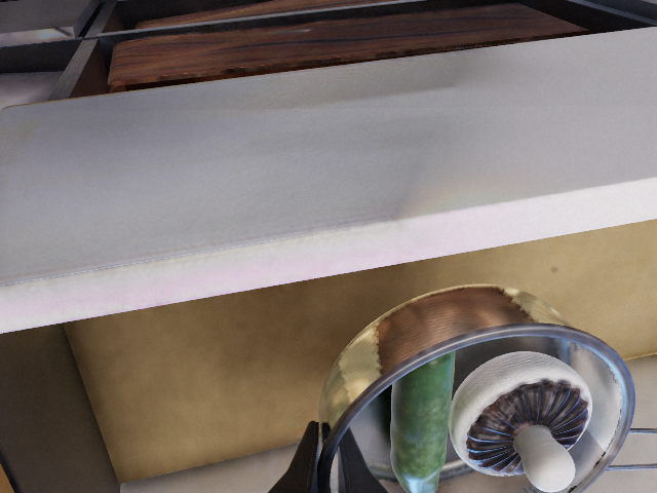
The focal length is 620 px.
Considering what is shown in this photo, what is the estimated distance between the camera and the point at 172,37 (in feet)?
1.387

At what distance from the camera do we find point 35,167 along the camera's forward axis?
7.48 inches

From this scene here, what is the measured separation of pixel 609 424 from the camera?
19.3cm

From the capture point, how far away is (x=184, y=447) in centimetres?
27.8

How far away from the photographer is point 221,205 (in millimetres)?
160

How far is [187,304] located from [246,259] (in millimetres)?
106

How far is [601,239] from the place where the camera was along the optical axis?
27.4 cm

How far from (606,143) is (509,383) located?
0.246 feet

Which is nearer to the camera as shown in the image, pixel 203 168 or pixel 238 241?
pixel 238 241

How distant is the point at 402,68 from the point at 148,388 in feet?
0.561

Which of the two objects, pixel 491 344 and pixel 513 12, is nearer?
pixel 491 344

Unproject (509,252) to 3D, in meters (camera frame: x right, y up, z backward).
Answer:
(0.078, -0.002, -0.265)

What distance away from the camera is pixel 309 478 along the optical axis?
156 millimetres

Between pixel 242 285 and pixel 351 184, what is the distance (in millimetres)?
41

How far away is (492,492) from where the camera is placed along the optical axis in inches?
8.56

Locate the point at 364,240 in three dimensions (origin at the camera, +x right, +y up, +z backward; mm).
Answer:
(9, 1, -148)

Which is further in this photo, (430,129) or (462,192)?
(430,129)
